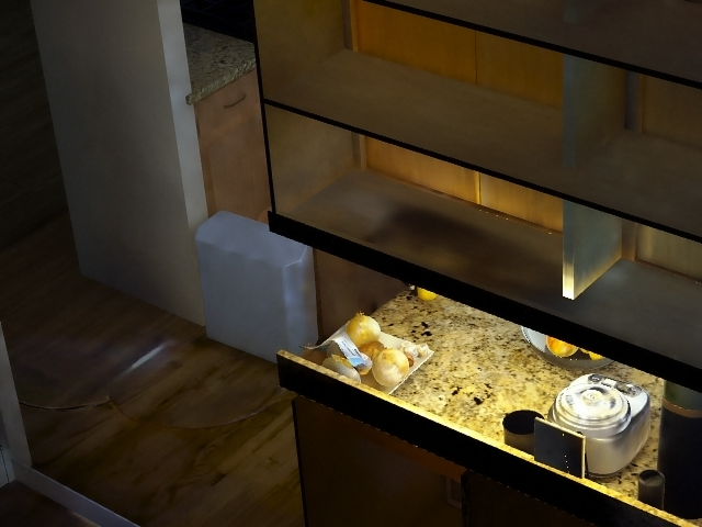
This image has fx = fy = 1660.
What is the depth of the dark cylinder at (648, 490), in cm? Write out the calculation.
Actual span ≈ 5.7 cm
Edges: (637, 490), (664, 490)
Span in pixels = 664 - 637 = 27 px
Distance from the camera = focal length × actual span / span in pixels = 1660 × 5.7 / 27 = 350.4 cm
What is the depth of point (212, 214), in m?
5.95
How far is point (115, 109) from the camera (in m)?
5.78
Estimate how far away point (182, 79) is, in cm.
557.9
